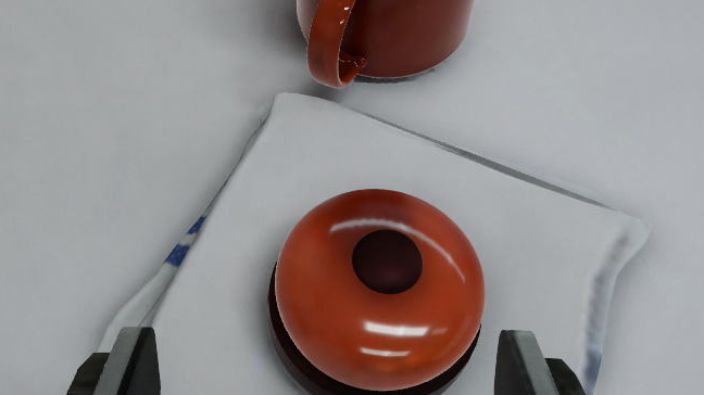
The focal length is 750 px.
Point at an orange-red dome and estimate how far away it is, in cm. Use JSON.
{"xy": [377, 334], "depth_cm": 20.9}
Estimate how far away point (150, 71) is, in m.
0.334
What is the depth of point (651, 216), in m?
0.293
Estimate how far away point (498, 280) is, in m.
0.260
